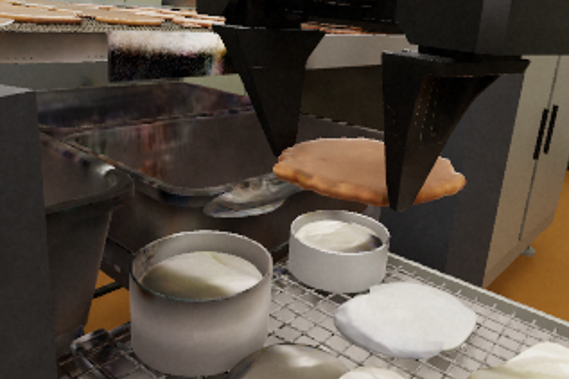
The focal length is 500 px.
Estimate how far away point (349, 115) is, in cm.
157.1
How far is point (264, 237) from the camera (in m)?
0.836
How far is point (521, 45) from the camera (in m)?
0.157
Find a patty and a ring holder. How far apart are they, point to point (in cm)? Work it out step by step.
Patty: pixel (363, 166), depth ~ 25.5 cm
Ring holder: pixel (192, 342), depth ~ 45.0 cm
Difference across the image ~ 21.3 cm
Depth difference = 45.0 - 25.5 = 19.5 cm
Total distance = sqrt(difference across the image**2 + depth difference**2) = sqrt(21.3**2 + 19.5**2) = 28.9 cm
